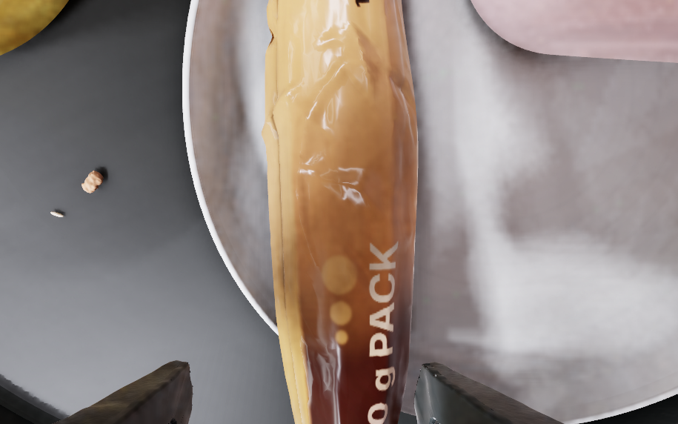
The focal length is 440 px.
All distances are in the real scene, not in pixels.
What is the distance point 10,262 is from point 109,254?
34 millimetres

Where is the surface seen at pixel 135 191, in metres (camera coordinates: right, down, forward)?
(-0.064, -0.006, 0.133)

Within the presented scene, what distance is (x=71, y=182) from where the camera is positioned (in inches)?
5.12

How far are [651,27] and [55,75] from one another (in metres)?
0.138

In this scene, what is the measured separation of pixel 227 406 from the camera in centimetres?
15.5

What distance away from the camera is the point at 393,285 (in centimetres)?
10.1

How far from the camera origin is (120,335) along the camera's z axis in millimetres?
144

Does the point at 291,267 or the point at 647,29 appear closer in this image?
the point at 647,29

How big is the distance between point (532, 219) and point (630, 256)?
1.36 inches

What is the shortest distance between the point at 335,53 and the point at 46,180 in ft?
0.322

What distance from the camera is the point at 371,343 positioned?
0.100m

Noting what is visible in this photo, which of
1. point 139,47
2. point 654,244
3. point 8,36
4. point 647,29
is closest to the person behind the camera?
point 647,29

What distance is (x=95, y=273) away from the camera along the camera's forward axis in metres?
0.138

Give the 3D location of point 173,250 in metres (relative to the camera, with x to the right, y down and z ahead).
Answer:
(-0.054, 0.013, 0.138)

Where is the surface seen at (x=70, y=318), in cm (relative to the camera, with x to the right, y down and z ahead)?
(-9.3, 3.7, 14.1)

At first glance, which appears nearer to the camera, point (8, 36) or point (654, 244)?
point (8, 36)

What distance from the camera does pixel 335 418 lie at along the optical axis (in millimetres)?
100

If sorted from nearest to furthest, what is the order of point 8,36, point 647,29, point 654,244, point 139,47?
point 647,29, point 8,36, point 139,47, point 654,244

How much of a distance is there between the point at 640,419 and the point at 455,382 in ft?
0.367

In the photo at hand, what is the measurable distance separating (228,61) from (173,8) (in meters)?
0.023

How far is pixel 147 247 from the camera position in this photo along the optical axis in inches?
5.41

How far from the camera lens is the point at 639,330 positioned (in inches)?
5.99

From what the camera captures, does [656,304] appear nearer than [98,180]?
No
